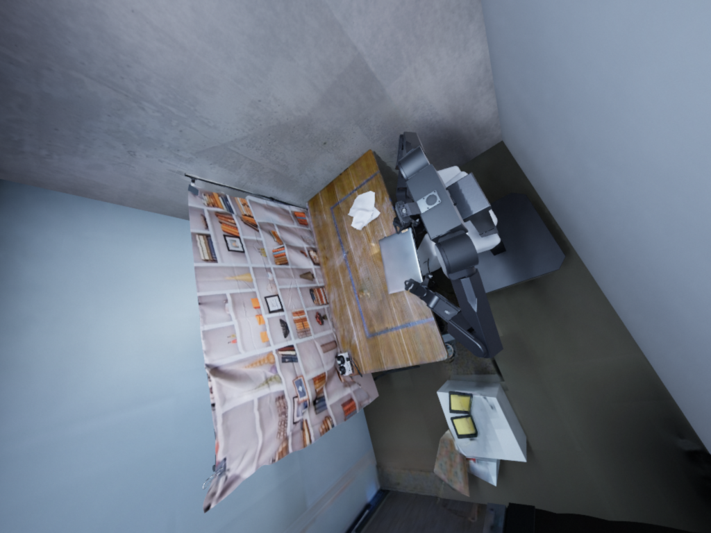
[INFO] the white box at (489, 425) depth estimate: 1.49m
[INFO] the spot at (214, 177) depth estimate: 1.54m
[INFO] the laptop at (396, 260) depth estimate: 1.38m
[INFO] the white carton at (485, 468) depth estimate: 1.47m
[INFO] the spot at (255, 98) depth estimate: 1.16m
[INFO] the white cloth at (366, 214) depth estimate: 1.53m
[INFO] the spot at (583, 413) range from camera: 1.45m
[INFO] Euclidean distance the white carton at (485, 468) to the spot at (214, 177): 2.67m
